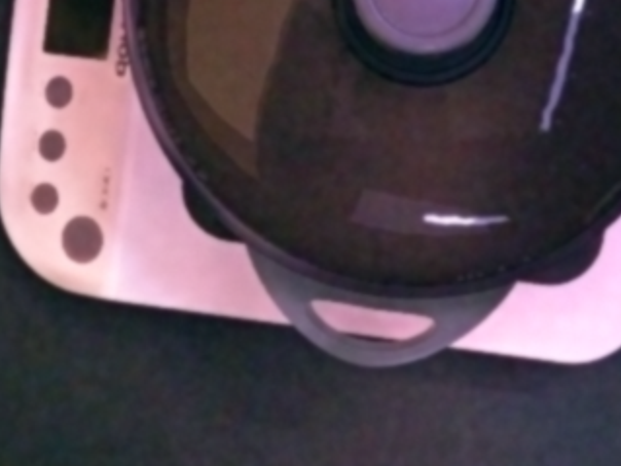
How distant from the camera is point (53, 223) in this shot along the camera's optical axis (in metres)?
0.279

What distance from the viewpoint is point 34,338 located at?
1.017 feet

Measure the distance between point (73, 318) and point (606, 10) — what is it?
7.49 inches

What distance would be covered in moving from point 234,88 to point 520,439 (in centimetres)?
16.0

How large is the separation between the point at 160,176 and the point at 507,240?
109mm

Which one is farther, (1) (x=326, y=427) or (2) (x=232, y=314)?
(1) (x=326, y=427)

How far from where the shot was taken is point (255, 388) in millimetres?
305

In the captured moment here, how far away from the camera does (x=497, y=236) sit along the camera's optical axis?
0.639 feet

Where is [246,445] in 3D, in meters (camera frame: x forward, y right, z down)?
(0.307, -0.019, 0.065)

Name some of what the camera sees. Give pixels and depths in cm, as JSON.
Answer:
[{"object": "smoked pot lid", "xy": [386, 59], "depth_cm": 18.7}]

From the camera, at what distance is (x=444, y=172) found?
0.192 meters

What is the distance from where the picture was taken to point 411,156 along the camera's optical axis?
0.191m

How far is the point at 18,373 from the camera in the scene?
1.021ft

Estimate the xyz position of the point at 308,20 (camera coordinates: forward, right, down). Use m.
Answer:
(0.190, 0.000, -0.041)

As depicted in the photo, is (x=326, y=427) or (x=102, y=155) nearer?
(x=102, y=155)

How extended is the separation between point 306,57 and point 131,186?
3.70 inches

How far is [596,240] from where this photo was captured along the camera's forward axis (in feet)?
0.852
